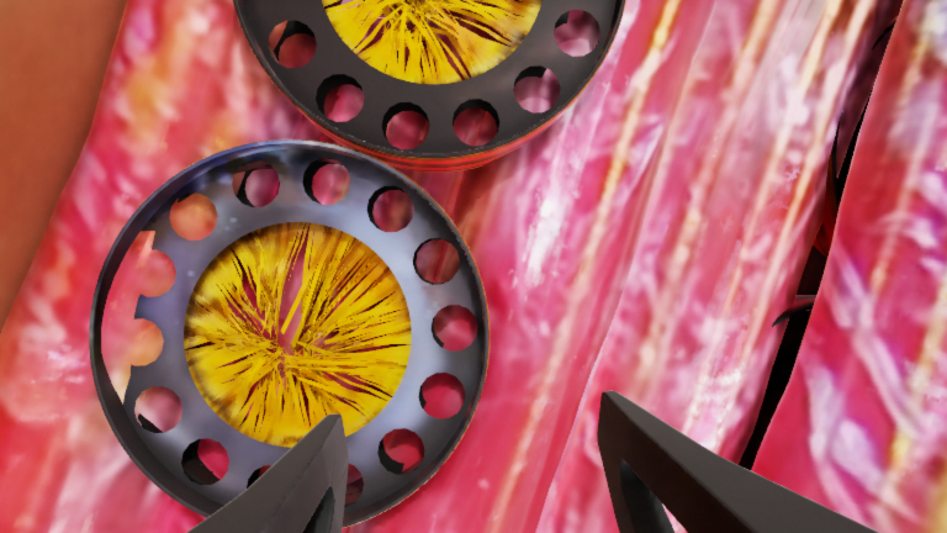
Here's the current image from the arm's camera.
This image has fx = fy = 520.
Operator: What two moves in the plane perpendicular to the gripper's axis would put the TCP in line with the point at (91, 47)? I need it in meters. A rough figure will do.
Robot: left: 0.15 and up: 0.07
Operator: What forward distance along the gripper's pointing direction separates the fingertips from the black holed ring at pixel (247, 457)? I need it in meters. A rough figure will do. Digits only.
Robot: 0.08
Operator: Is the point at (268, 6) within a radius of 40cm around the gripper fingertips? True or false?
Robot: true
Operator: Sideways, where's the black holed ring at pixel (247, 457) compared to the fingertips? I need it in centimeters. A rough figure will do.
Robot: left: 9
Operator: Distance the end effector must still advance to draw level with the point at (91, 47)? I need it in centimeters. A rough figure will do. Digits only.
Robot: 16
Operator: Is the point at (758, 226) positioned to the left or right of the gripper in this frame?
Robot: right
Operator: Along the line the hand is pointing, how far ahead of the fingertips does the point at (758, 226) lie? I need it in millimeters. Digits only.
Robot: 130
